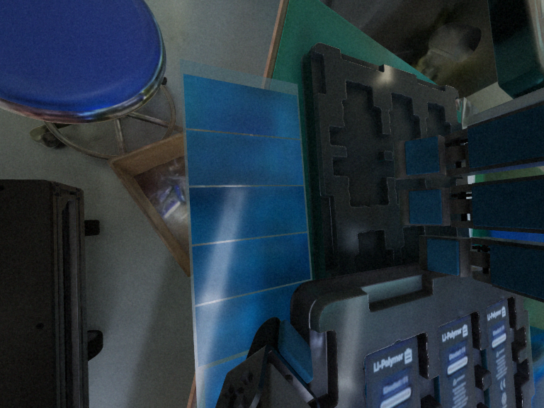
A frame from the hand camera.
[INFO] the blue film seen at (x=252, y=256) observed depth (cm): 17.9
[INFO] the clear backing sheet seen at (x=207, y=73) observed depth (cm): 17.5
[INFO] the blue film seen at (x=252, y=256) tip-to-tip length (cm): 9.6
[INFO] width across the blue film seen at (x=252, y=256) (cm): 4.2
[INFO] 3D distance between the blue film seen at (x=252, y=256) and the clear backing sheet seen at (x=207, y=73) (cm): 15.3
